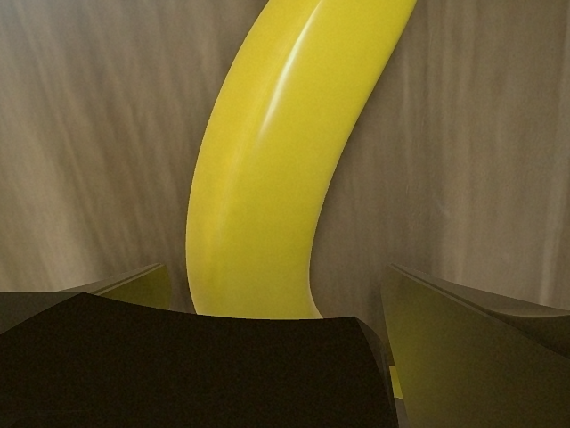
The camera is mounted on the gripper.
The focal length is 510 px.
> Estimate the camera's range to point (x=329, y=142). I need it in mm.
Roughly 121 mm from the viewpoint.
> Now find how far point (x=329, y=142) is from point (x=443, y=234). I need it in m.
Around 0.08 m, point to point.
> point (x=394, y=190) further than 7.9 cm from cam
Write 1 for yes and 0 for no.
1
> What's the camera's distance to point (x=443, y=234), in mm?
It's roughly 185 mm from the lens.
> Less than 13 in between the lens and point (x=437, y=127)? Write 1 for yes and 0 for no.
1
